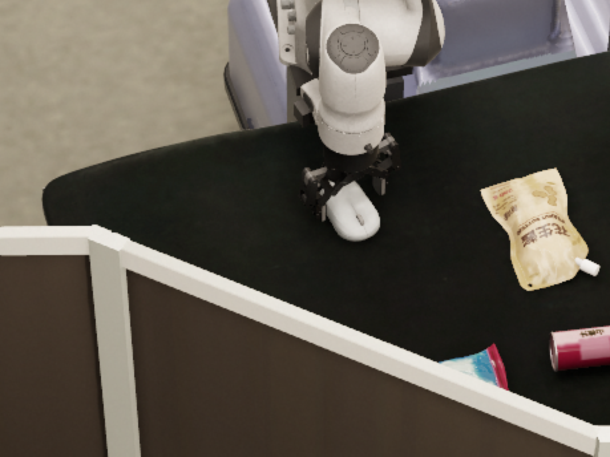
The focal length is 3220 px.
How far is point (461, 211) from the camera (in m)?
4.449
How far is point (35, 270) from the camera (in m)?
3.175
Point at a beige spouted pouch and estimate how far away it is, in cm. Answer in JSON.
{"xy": [530, 226], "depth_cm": 440.9}
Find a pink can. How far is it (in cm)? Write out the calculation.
Pixel: (568, 354)
Edge pixels: (583, 329), (588, 367)
Apparent size = √((588 - 583)² + (367 - 329)²) = 38 px
Actual size ≈ 5.1 cm
Distance = focal length × actual size / apparent size = 3220 × 5.1 / 38 = 432.2 cm
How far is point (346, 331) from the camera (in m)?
3.066
